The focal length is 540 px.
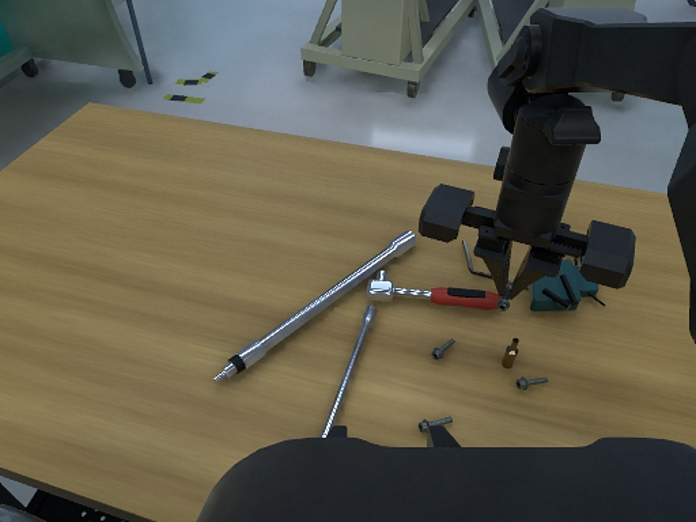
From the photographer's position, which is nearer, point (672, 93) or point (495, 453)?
point (495, 453)

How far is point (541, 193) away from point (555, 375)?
20.9cm

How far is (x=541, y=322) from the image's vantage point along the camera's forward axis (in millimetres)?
597

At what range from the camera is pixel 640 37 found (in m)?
0.27

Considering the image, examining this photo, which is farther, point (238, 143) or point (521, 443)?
point (238, 143)

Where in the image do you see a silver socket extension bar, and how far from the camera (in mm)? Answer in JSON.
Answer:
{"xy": [370, 311], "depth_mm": 589}

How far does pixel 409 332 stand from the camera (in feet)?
1.92

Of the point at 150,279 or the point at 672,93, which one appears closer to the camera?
the point at 672,93

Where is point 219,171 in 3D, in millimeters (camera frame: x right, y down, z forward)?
(-189, -131, 798)

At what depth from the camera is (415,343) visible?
0.58 metres

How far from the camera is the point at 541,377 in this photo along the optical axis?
54.6 cm

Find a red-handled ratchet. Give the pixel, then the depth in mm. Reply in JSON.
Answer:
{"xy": [384, 290], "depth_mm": 607}

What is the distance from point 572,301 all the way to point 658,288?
129 mm

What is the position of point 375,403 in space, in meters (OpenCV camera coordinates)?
(0.027, 0.138, 0.524)

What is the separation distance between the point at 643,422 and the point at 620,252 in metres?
0.17

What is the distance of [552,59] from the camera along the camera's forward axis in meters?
0.36

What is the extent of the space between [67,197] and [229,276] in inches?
11.44

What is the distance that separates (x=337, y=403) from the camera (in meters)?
0.51

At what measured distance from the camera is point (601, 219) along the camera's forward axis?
2.378ft
